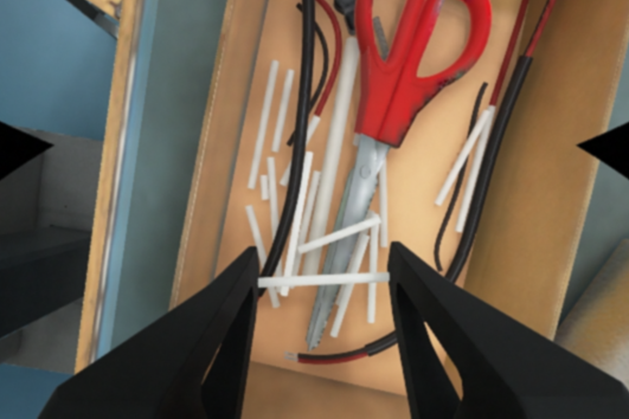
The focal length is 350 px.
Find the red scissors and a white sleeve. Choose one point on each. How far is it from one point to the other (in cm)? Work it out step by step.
Red scissors: at (383, 90), depth ~ 15.4 cm
White sleeve: at (479, 156), depth ~ 16.8 cm
Offset across the image ~ 5.5 cm
Depth offset = 16.8 - 15.4 = 1.4 cm
Distance = sqrt(offset across the image**2 + depth offset**2) = sqrt(5.5**2 + 1.4**2) = 5.7 cm
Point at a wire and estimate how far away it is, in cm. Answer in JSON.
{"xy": [315, 98], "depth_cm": 16.6}
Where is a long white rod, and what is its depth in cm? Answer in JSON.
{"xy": [332, 155], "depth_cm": 16.3}
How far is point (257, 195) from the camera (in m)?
0.17
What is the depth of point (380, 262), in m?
0.17
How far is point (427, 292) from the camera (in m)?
0.09
